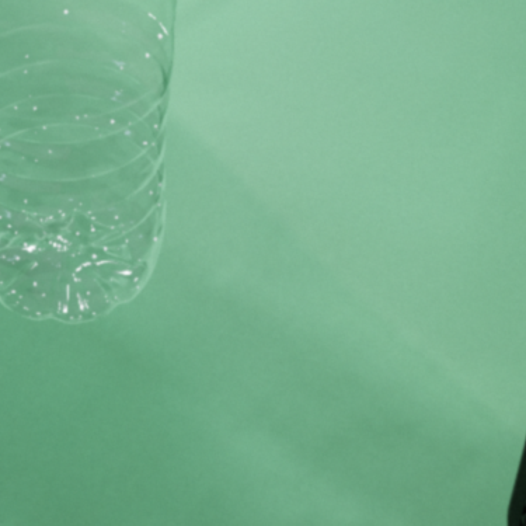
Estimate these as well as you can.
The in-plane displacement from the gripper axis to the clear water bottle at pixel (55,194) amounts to 1.1in to the left and 1.1in down.
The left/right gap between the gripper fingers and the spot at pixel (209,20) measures 0.7in to the right.
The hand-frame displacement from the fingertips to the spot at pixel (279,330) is 1.4in to the right, 3.2in down and 6.5in forward.
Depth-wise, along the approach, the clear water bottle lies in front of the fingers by 5.5in.
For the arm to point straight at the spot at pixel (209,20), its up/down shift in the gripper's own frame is 1.0in down.
